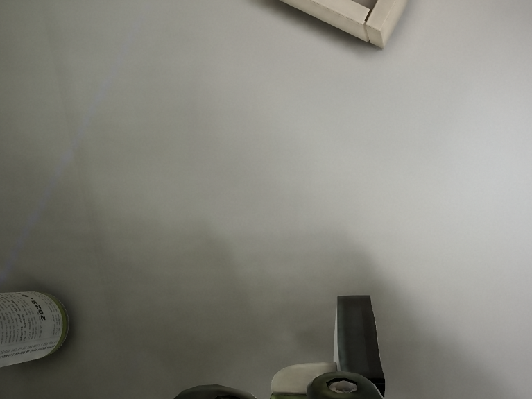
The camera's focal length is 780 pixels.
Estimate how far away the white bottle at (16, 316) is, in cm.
25.6
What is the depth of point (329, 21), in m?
0.277
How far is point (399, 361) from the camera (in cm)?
27.1
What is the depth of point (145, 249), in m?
0.284
